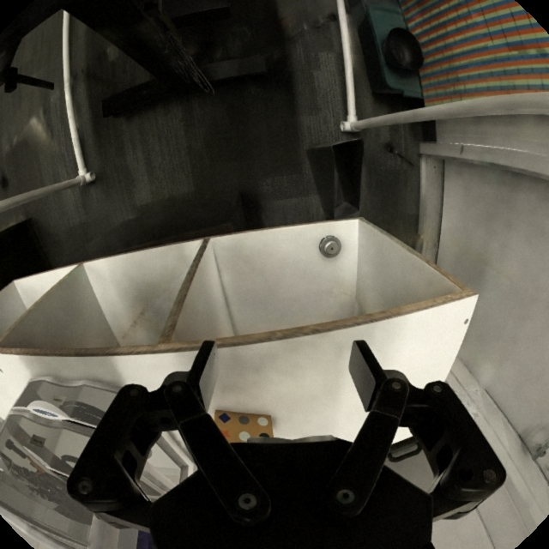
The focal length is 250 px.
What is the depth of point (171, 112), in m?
0.760
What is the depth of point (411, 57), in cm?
53.8
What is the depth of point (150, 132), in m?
0.782
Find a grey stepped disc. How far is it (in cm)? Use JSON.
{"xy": [327, 243], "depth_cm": 47.3}
